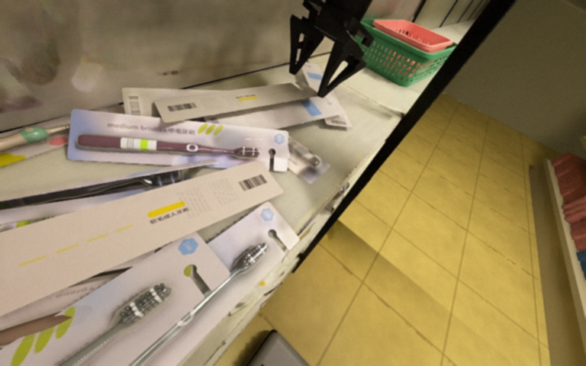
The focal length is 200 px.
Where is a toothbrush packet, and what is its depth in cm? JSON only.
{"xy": [252, 245], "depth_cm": 19.4}
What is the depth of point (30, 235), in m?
0.140
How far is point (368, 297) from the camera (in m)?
1.372
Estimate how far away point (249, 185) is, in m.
0.229
